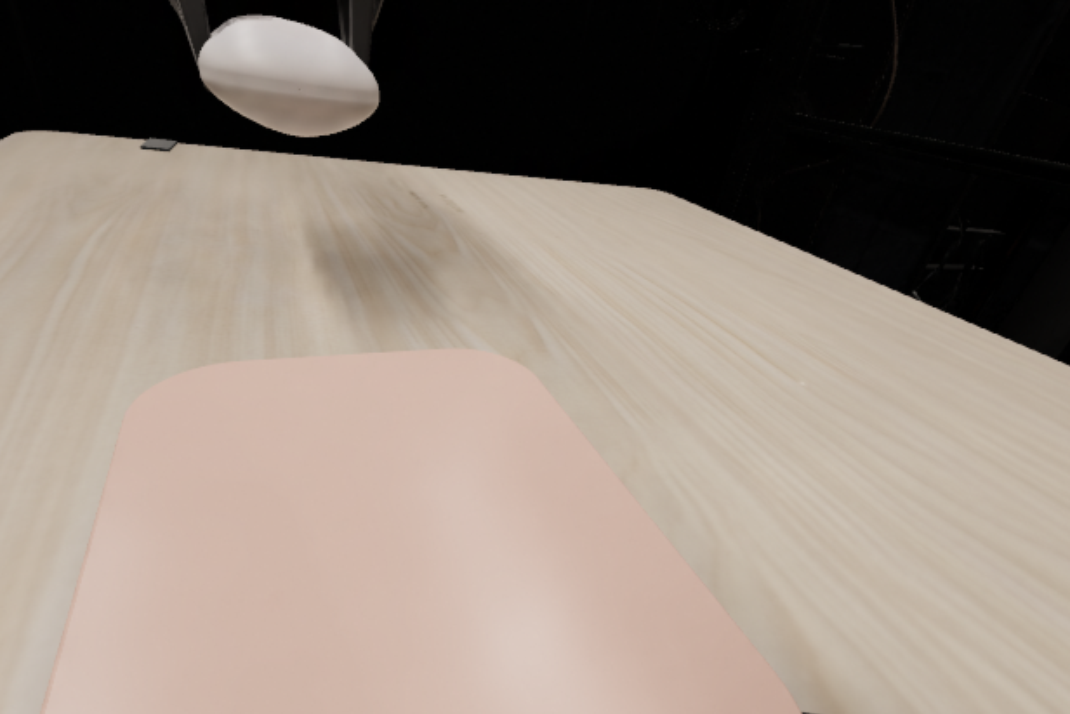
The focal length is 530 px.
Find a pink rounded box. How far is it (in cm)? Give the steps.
Pixel: (346, 692)
Edge pixels: (40, 711), (800, 711)
Apparent size = 800 - 40 = 760 px
Physical size ≈ 9.1 cm
Distance = focal length * physical size / apparent size = 530 * 9.1 / 760 = 6.3 cm
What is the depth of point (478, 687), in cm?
6.8
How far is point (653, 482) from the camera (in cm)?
16.5
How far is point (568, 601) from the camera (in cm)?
8.1
